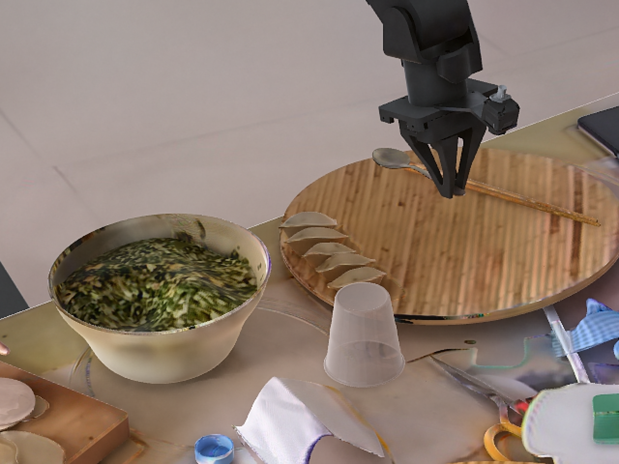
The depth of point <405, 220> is 2.08m.
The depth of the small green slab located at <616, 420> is 1.79m.
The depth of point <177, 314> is 1.85m.
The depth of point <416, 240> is 2.04m.
